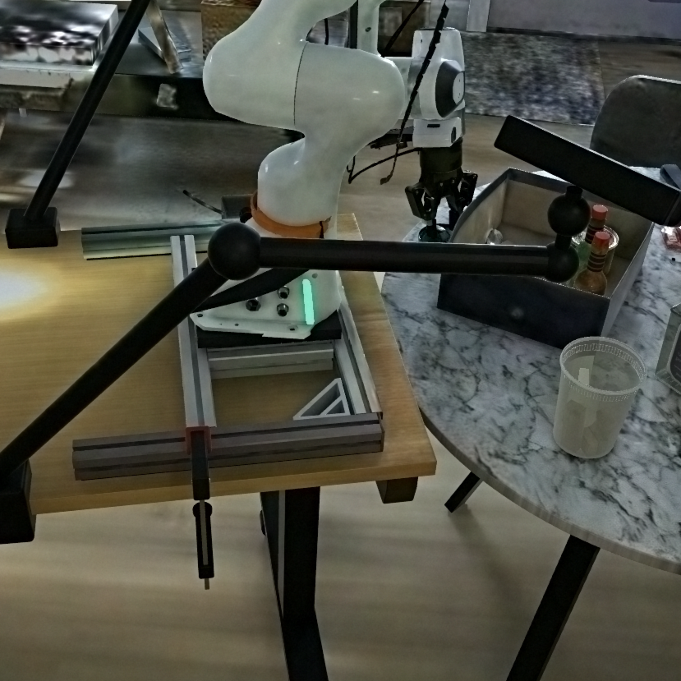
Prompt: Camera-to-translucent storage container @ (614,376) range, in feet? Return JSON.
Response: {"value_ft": 4.6}

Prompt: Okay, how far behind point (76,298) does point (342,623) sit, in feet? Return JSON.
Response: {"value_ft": 1.6}

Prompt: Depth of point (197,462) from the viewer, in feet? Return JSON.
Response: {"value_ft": 4.0}

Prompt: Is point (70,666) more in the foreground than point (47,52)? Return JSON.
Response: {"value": true}

